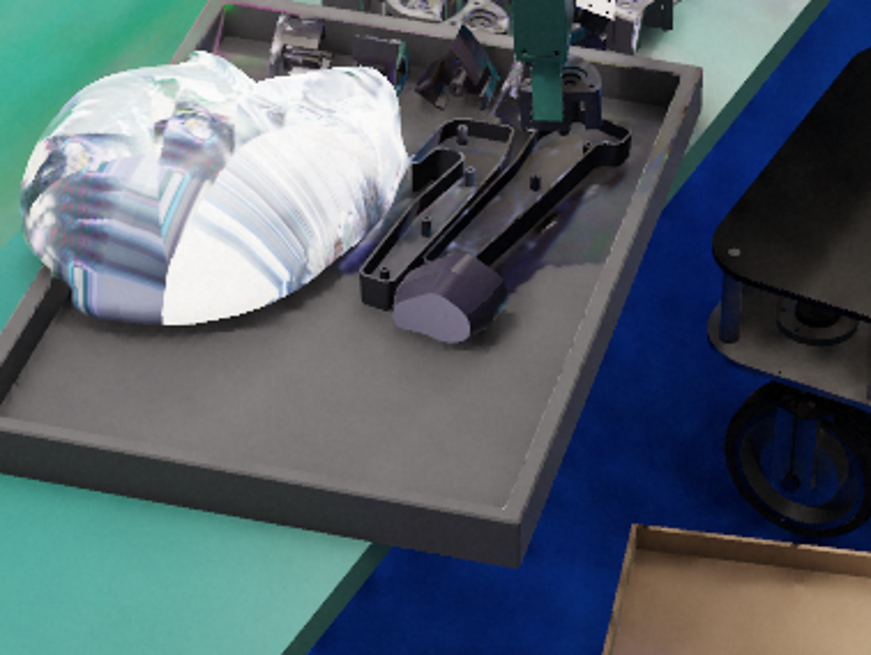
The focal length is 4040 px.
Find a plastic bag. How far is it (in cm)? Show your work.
Location: (284, 176)
Edges: (21, 217), (405, 150)
Size in the image = √((405 - 21)² + (217 - 150)²) = 390 px
True size ≈ 33.2 cm
Distance from the camera = focal length · true size / size in the image = 4040 · 33.2 / 390 = 343.9 cm
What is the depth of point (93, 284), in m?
3.247
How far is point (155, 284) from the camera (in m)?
3.243
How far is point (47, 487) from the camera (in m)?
3.122
